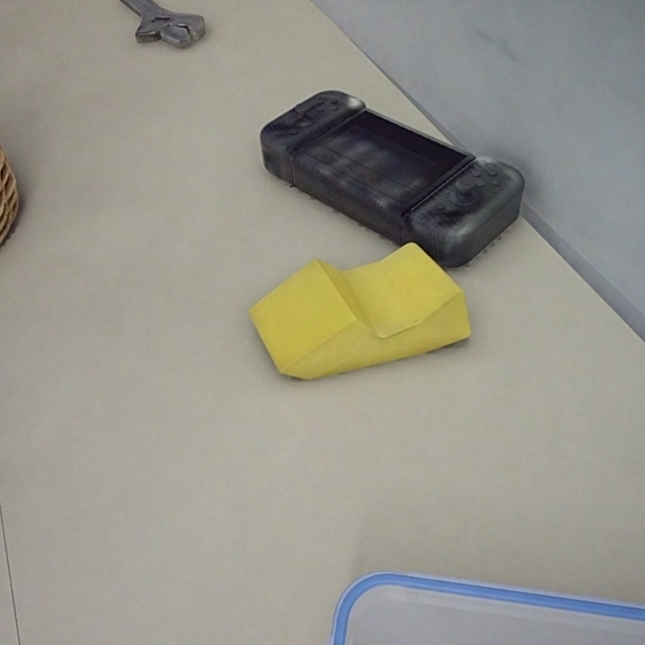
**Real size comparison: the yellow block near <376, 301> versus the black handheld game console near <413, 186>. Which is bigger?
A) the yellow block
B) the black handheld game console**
B) the black handheld game console

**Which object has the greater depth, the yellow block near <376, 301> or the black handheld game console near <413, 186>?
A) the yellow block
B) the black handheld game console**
B) the black handheld game console

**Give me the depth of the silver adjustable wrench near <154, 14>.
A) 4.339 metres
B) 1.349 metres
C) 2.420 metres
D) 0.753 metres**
D) 0.753 metres

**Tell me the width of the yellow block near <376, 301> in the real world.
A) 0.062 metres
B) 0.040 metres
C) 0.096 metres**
A) 0.062 metres

